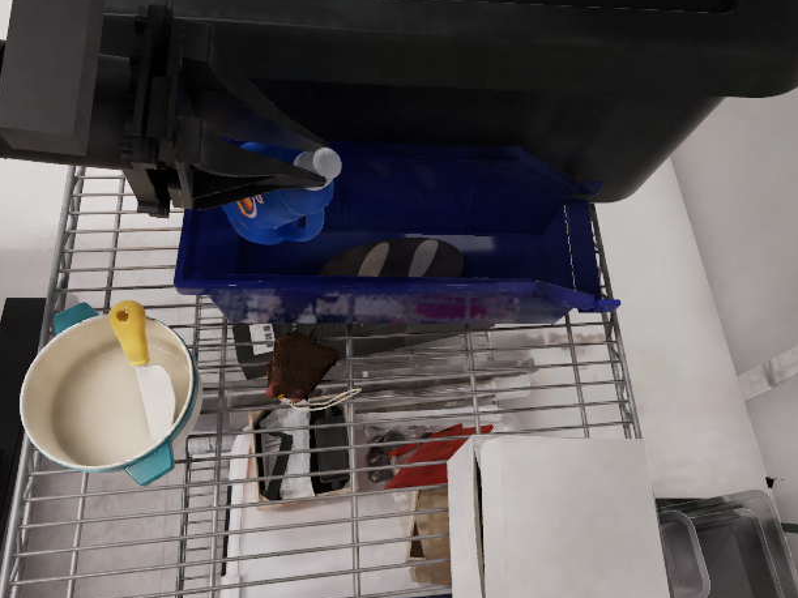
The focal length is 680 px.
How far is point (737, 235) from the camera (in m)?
1.466
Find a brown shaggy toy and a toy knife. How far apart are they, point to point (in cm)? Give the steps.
Brown shaggy toy: at (290, 357), depth ≈ 59.0 cm
Toy knife: at (150, 385), depth ≈ 56.4 cm
Offset across the image ≈ 11.0 cm
Depth offset = 59.0 − 56.4 = 2.6 cm
Total distance = √(offset across the image² + depth offset²) = √(11.0² + 2.6²) = 11.3 cm
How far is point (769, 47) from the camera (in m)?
0.469
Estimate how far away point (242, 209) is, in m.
0.472
